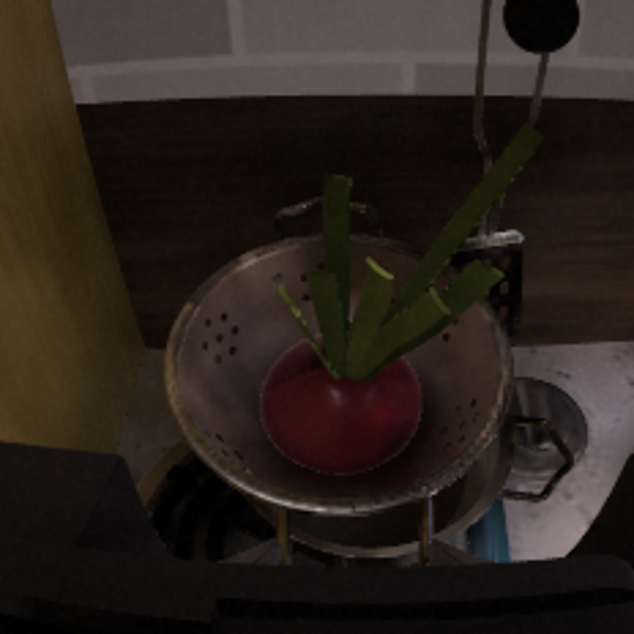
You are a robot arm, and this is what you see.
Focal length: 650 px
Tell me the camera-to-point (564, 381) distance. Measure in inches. 11.5 inches
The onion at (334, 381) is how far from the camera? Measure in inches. 7.2 inches
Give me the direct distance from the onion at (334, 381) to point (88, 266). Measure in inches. 4.6 inches
